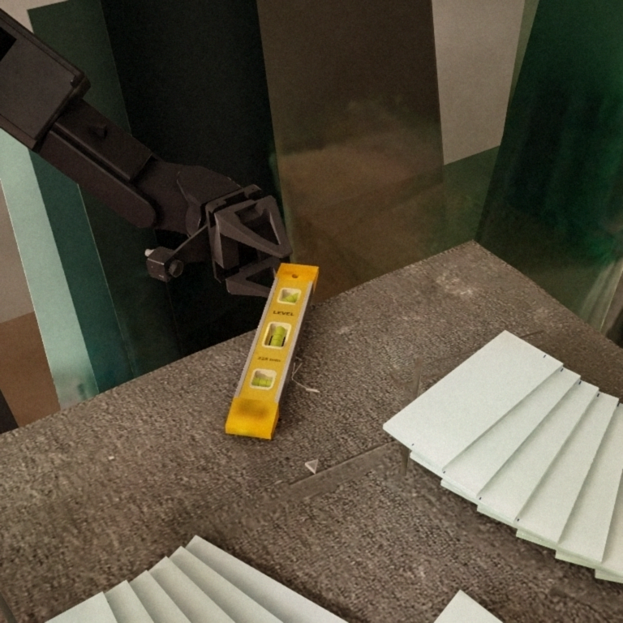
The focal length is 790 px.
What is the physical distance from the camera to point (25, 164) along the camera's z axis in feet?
4.412

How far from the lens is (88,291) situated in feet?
4.665

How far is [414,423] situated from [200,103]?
792 mm

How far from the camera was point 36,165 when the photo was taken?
4.220 feet

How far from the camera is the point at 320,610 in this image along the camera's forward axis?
539 millimetres

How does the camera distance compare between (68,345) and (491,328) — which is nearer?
(491,328)

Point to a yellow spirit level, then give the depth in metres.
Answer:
(245, 420), 0.657 metres

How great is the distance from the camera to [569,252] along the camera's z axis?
1.709m

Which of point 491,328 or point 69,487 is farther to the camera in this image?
point 491,328

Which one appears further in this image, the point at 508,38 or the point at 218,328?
the point at 508,38

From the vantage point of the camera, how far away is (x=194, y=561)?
0.561 m

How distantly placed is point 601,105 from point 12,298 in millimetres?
1372

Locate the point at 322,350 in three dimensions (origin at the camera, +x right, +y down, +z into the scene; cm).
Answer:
(1.0, 3.6, 74.0)

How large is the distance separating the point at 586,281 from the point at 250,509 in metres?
1.269

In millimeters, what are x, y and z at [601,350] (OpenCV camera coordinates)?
(269, 37, 734)

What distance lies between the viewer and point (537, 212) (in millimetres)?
1761

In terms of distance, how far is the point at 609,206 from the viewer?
1617 mm

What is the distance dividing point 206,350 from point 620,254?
3.765ft
